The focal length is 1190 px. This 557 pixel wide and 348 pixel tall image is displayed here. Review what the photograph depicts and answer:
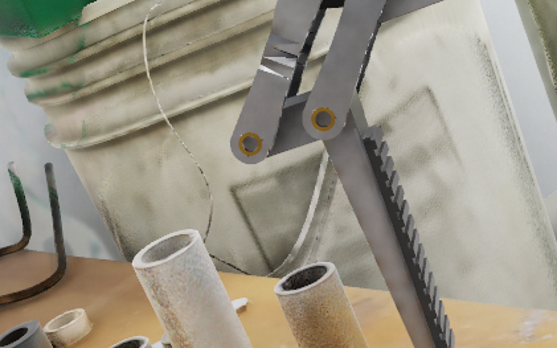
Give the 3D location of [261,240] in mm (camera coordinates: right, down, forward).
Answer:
(-11, 40, 717)

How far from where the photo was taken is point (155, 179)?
0.722 m

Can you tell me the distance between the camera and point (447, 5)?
73.5 centimetres

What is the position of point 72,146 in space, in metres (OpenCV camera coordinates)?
(-0.131, -0.018, 0.744)

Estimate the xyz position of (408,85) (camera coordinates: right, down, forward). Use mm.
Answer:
(76, -52, 711)

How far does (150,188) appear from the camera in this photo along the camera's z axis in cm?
72.8

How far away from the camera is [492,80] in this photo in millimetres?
776

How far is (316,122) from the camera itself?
295mm

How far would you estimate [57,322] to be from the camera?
0.666 metres

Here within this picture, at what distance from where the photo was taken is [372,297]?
543mm

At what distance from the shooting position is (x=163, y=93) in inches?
27.27

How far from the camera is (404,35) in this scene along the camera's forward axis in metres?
0.707
